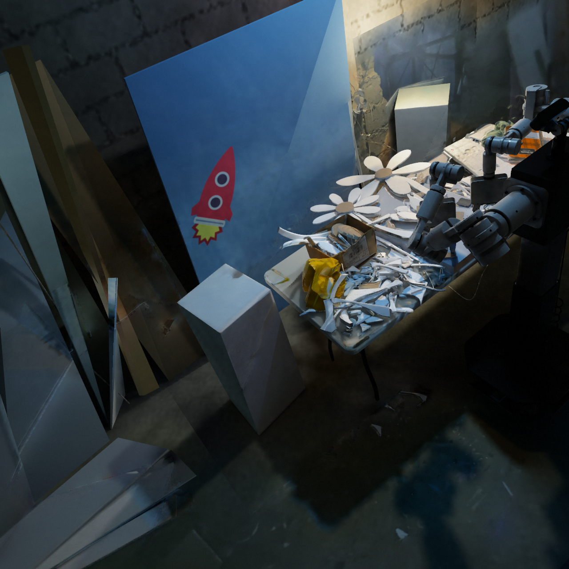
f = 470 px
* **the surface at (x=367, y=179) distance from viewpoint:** 2.94 m
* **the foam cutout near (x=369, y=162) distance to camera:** 3.06 m
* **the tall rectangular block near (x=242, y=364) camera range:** 2.38 m
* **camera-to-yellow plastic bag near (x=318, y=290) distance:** 2.22 m
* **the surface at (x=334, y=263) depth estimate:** 2.27 m
